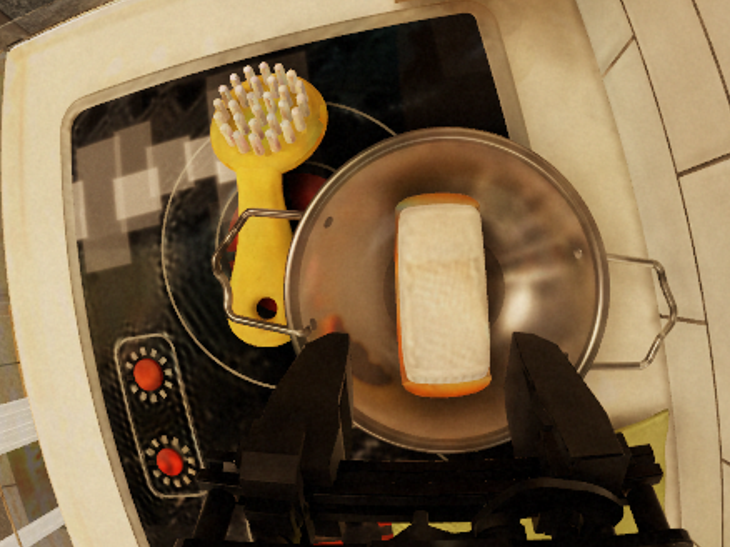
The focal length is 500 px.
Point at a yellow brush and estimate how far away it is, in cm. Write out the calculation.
Position in the image: (282, 137)
Edges: (236, 180), (293, 70)
Apparent size = sqrt((293 - 236)^2 + (180 - 70)^2) = 124 px
True size: about 4.2 cm
Distance = focal length * true size / apparent size = 500 * 4.2 / 124 = 16.9 cm
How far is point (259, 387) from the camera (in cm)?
17.1
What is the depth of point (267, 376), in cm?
17.2
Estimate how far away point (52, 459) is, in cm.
17.2
